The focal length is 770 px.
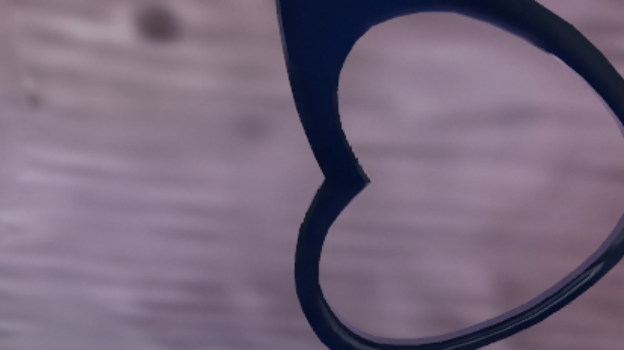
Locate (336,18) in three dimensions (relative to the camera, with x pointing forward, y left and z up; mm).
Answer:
(104, -4, 21)

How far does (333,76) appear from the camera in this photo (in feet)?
0.355

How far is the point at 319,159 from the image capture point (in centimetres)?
11.5

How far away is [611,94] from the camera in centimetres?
11.1

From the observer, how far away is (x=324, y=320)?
0.125m

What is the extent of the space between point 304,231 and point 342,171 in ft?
0.039

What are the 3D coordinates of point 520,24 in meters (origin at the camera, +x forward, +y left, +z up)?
(0.105, -0.029, 0.021)

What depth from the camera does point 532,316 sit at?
0.406 feet

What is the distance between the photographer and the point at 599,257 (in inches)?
4.78

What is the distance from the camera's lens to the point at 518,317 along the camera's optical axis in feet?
0.407

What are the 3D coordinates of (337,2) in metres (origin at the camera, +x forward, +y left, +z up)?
(0.102, -0.004, 0.022)

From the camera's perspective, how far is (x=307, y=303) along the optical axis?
4.90 inches

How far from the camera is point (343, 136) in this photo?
0.113 metres
